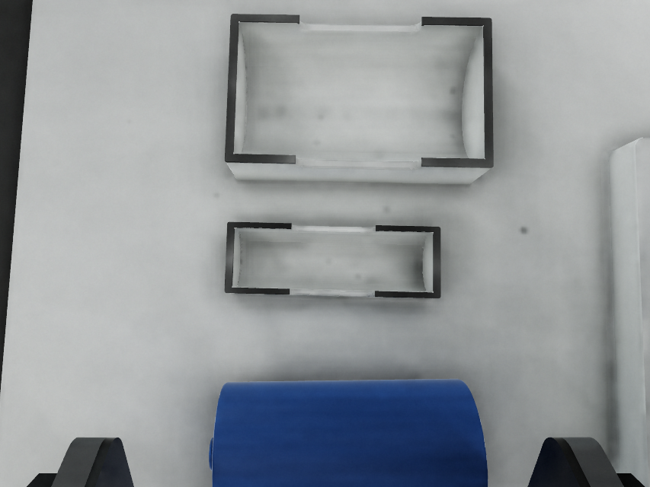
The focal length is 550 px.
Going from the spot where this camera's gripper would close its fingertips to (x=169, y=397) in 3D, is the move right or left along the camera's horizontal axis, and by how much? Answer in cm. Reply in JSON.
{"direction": "left", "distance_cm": 4.3}

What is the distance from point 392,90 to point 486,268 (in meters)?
0.056

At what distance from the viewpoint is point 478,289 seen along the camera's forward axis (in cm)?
15.2

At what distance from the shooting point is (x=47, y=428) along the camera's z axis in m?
0.145

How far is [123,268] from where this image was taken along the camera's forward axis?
0.492ft

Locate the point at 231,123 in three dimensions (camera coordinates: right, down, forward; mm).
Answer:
(-23, -30, 134)

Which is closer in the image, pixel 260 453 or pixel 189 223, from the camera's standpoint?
pixel 260 453

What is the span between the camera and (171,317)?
149 millimetres

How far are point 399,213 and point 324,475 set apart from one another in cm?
7.3

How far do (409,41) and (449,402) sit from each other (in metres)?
0.092

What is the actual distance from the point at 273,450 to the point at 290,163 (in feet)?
0.217

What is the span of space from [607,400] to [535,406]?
0.019 m

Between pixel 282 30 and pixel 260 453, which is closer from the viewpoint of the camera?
pixel 260 453

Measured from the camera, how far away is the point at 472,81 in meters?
0.147

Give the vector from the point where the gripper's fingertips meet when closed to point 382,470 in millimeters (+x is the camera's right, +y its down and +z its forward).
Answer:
(11, 8, 15)

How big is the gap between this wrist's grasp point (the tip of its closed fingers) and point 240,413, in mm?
29

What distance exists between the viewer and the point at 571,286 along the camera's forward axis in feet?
0.501

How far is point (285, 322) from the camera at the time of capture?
5.89 inches

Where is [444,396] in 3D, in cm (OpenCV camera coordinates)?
(2.7, 3.4, 12.4)

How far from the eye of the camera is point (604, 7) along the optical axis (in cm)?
16.2

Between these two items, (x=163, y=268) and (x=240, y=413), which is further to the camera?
(x=163, y=268)

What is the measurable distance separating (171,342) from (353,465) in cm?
6.2

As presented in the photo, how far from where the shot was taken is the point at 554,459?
92 mm

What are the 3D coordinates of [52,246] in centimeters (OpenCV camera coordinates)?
(-7.7, 0.1, 15.0)
